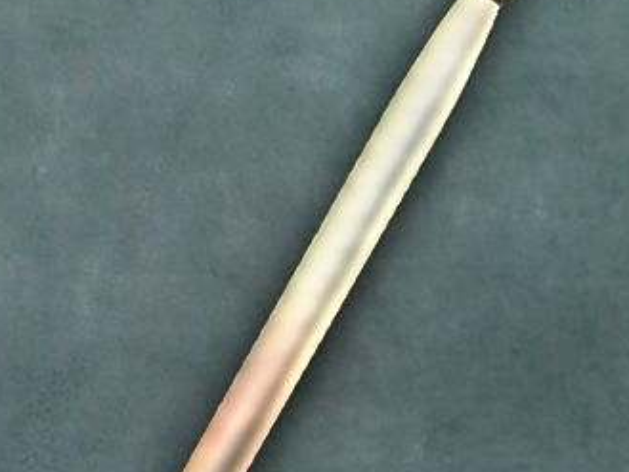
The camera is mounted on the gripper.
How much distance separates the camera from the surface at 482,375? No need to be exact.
42 cm
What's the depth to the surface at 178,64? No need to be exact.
40 cm
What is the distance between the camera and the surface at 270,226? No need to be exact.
41 cm
